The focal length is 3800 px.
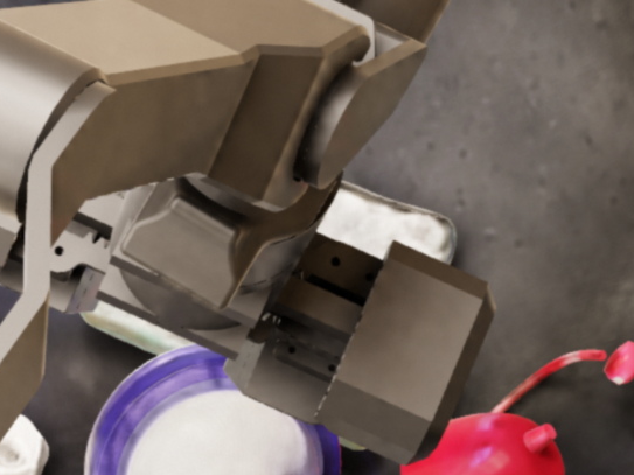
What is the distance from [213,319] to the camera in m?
1.17

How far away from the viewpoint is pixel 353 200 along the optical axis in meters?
1.41

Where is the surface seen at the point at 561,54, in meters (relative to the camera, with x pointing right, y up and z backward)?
(0.090, 0.067, -1.399)

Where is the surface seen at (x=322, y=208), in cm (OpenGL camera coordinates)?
(0.2, 0.8, -109.5)

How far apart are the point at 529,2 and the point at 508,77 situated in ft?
0.10

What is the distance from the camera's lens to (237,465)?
1339 mm

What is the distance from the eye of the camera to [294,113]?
39.75 inches

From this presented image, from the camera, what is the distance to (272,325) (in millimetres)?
1202

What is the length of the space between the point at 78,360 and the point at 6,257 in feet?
0.77

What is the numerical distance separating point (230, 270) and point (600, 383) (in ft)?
1.15

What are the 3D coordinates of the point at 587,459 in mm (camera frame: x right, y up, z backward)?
(99, -81, -1386)

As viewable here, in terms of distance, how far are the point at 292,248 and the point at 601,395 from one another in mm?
311

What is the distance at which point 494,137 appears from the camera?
55.88 inches

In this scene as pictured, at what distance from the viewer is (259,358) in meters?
1.22

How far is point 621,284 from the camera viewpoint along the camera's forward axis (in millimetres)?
1396

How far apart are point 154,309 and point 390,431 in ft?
0.28

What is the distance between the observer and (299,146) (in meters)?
1.03

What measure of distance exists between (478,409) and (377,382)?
0.745ft
